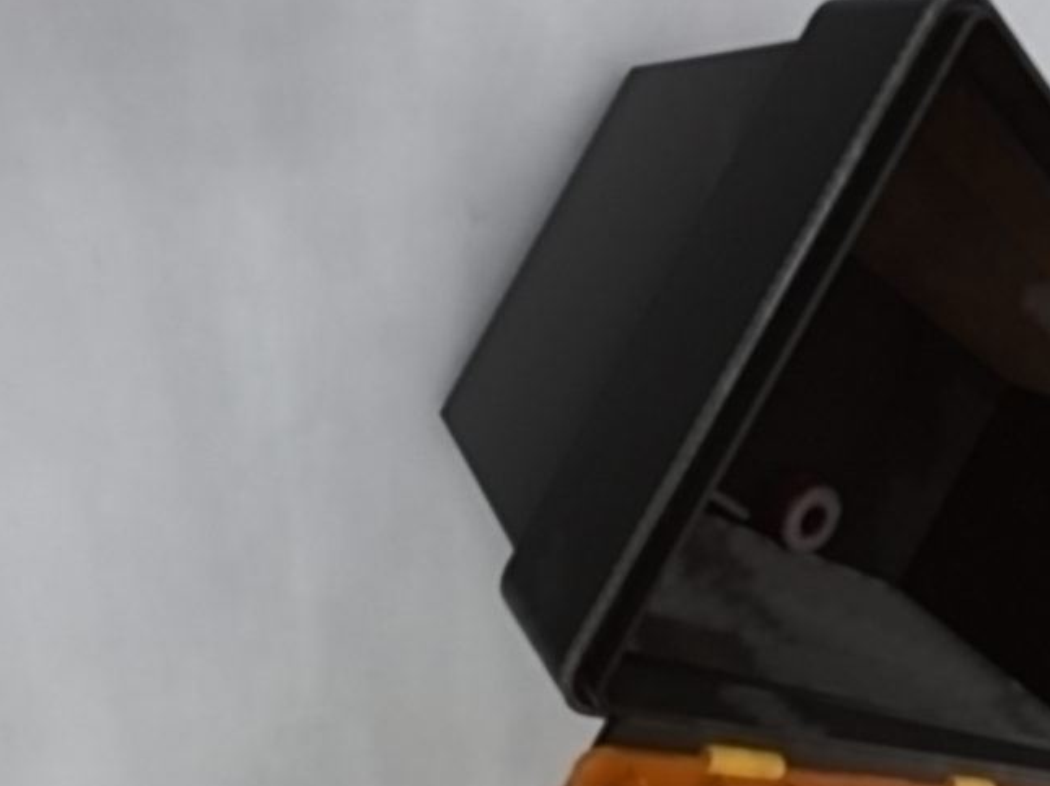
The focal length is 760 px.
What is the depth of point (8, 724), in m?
0.243
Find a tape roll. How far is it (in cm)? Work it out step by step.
Location: (814, 515)
Edge pixels: (778, 546), (821, 480)
Span in pixels = √((821 - 778)² + (546 - 480)²) = 79 px
True span ≈ 3.9 cm
Depth = focal length · true span / span in pixels = 760 · 3.9 / 79 = 37.5 cm
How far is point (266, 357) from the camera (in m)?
0.251
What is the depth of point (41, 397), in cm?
22.3
